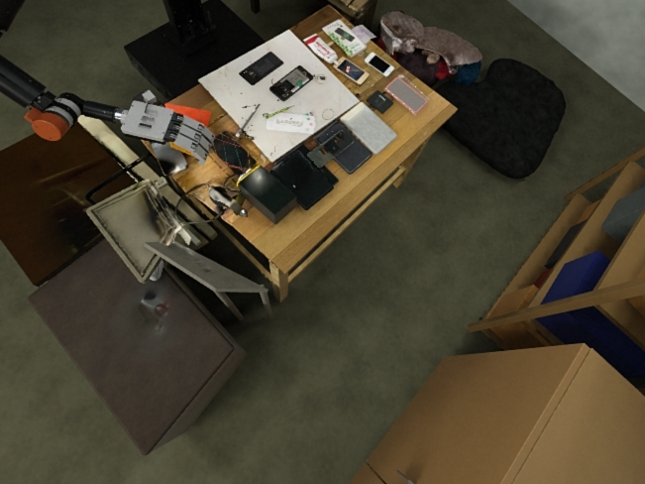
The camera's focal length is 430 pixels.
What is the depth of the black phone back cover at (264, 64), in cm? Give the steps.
True size ≈ 15.9 cm
Endpoints: (244, 80), (277, 56)
Size in the image = √((277 - 244)² + (80 - 56)²) = 41 px
Distance = focal length × true size / size in the image = 430 × 15.9 / 41 = 166.8 cm
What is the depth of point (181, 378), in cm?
134.3
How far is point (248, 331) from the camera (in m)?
1.936
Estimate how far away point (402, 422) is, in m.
1.782
